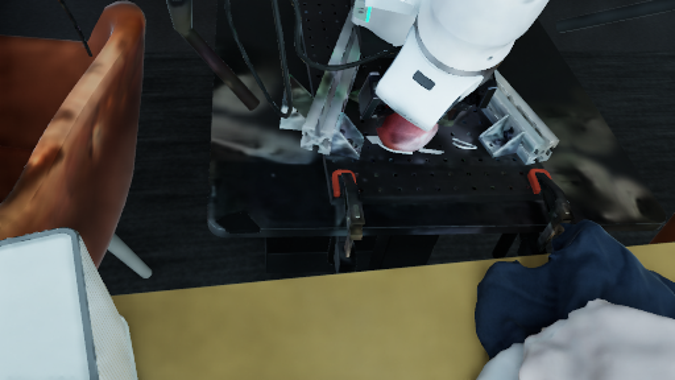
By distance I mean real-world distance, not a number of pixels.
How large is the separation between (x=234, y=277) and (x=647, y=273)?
1.058m

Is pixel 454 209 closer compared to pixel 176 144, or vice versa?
pixel 454 209

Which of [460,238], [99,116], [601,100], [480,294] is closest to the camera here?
[480,294]

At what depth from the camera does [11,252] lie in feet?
1.328

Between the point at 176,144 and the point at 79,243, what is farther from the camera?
the point at 176,144

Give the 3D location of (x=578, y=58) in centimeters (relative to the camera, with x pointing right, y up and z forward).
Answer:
(106.3, 57.9, 237.0)

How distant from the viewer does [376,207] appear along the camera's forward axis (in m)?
0.666

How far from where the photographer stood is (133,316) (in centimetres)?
55.1

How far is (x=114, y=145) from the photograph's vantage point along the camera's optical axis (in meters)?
0.871

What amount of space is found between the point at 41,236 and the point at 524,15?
399 millimetres

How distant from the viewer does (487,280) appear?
0.615 m

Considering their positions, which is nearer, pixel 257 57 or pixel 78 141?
pixel 78 141

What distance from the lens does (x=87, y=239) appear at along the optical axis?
879 millimetres

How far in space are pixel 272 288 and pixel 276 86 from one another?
0.334 metres

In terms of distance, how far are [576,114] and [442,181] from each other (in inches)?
12.12

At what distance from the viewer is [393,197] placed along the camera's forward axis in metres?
0.665

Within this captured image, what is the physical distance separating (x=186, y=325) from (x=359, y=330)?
180mm

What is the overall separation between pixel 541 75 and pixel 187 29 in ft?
1.978

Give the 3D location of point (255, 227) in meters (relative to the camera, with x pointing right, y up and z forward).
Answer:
(-0.095, -0.043, 0.619)

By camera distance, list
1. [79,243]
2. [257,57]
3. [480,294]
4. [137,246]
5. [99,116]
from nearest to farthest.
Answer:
[79,243] → [480,294] → [99,116] → [257,57] → [137,246]

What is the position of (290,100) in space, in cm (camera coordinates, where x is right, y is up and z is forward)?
(-4.2, 8.0, 48.1)

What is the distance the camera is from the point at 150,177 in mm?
1632

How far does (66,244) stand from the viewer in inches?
16.34
